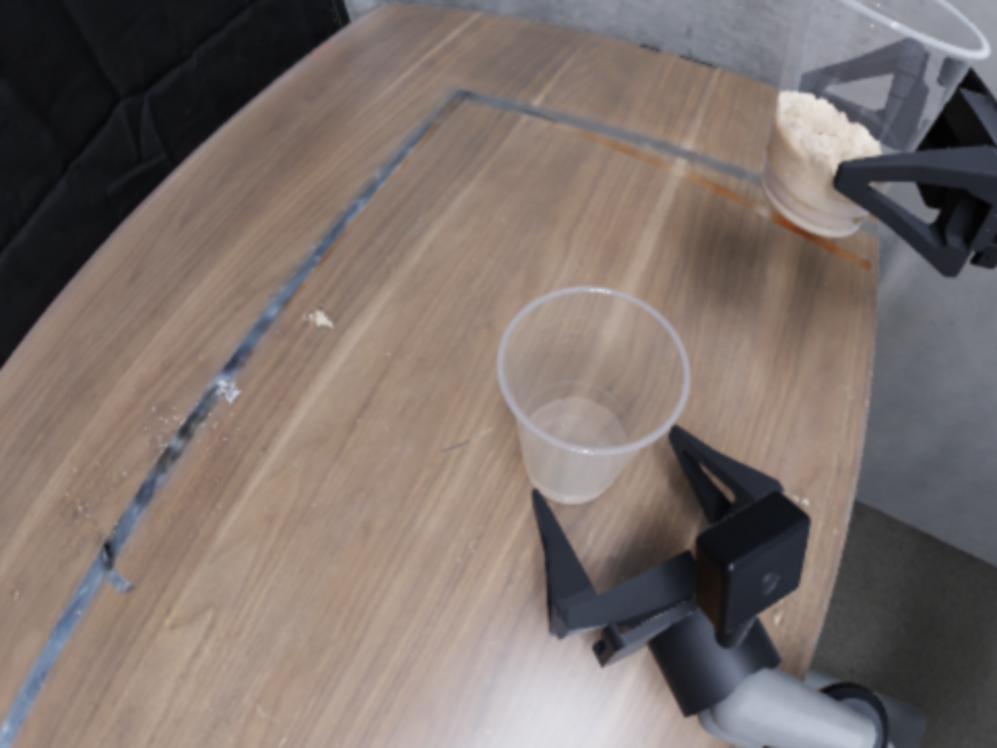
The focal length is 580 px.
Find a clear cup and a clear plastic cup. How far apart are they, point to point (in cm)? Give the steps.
Clear cup: at (863, 102), depth ≈ 16.6 cm
Clear plastic cup: at (601, 364), depth ≈ 33.3 cm
Offset in the image plane ≈ 12.2 cm
Depth offset = 33.3 − 16.6 = 16.7 cm
Distance = √(offset in the image plane² + depth offset²) = √(12.2² + 16.7²) = 20.7 cm
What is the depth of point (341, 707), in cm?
31.2
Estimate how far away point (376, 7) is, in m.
0.759
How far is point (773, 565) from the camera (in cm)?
17.7
